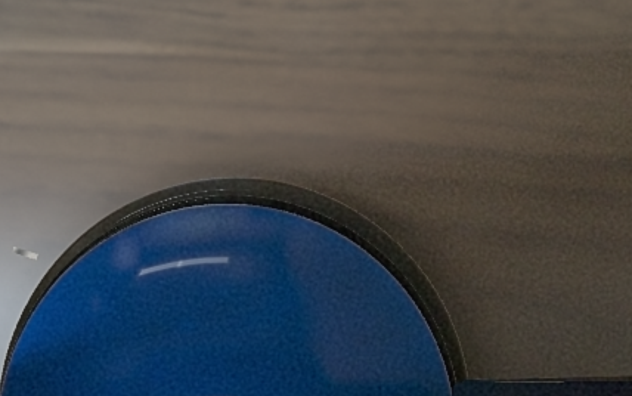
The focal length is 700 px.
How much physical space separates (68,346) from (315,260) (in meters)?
0.040

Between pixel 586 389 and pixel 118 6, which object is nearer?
pixel 586 389

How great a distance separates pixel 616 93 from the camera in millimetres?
152

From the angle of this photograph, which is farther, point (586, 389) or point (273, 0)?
point (273, 0)

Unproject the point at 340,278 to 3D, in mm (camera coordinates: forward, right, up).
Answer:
(108, 4, -13)

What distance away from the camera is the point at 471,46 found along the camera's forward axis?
152mm

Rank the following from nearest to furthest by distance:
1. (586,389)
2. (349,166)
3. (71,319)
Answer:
1. (586,389)
2. (71,319)
3. (349,166)

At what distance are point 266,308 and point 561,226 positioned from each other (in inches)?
2.89

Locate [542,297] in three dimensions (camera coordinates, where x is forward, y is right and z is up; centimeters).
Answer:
(14.5, 4.6, -2.0)

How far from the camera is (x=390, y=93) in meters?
0.149

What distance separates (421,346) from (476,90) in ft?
0.209

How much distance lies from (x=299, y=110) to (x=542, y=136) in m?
0.051

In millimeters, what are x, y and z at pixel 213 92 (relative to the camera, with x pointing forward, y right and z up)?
(147, -22, 22)

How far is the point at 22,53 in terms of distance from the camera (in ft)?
0.481

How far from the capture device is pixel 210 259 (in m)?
0.106

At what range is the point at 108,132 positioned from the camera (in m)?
0.145

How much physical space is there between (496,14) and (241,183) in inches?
2.63

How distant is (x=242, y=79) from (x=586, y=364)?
92 millimetres

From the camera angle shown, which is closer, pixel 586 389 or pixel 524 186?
pixel 586 389

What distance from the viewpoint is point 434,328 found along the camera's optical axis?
0.118 meters

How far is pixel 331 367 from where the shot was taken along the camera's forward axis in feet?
0.335

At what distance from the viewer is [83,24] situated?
0.148 m

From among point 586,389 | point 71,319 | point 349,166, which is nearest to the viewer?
point 586,389
